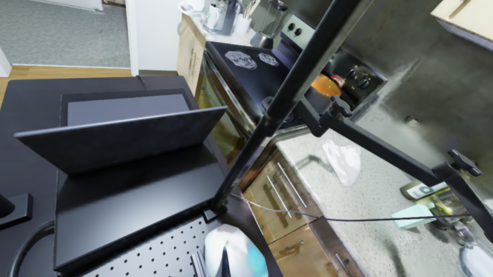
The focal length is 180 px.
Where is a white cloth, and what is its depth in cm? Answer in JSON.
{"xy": [345, 169], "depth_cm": 78.8}
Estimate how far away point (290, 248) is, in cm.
78.0
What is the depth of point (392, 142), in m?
0.965
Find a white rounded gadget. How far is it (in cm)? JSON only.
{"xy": [245, 271], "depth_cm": 39.1}
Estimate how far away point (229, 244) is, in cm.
41.5
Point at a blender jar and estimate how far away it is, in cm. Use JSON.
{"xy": [273, 9], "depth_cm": 126.5}
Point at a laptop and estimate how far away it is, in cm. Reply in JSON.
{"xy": [109, 135], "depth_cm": 32.6}
